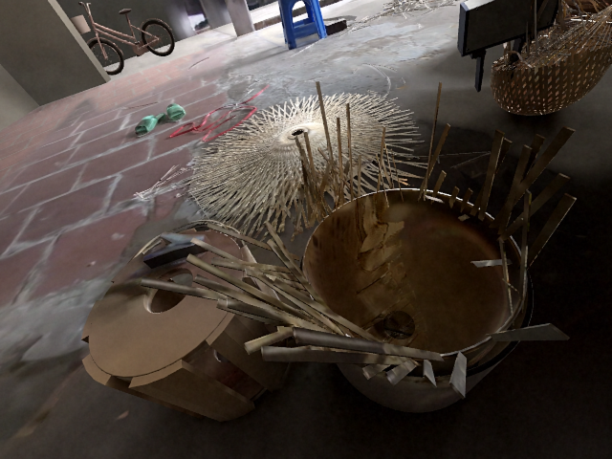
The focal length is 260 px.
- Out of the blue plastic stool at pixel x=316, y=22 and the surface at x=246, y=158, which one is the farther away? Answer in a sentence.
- Seen from the camera, of the blue plastic stool at pixel x=316, y=22 and the surface at x=246, y=158 the further one is the blue plastic stool at pixel x=316, y=22.
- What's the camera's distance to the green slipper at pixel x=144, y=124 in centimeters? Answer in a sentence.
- The green slipper at pixel x=144, y=124 lies at roughly 126.7 centimetres from the camera.
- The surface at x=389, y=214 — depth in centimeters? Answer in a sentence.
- In this image, the depth of the surface at x=389, y=214 is roughly 34.1 centimetres.
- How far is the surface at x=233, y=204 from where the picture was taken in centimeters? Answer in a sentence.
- The camera is separated from the surface at x=233, y=204 by 66.5 centimetres.
